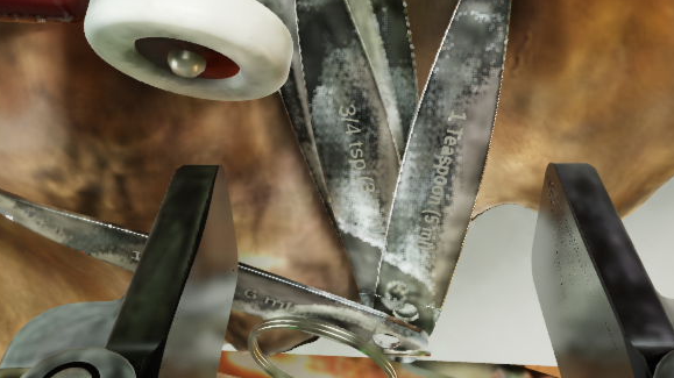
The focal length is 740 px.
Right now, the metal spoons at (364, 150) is 0.011 metres from the gripper tips.
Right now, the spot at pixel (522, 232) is 0.104 metres from the gripper tips.
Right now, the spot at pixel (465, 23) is 0.030 metres from the gripper tips.
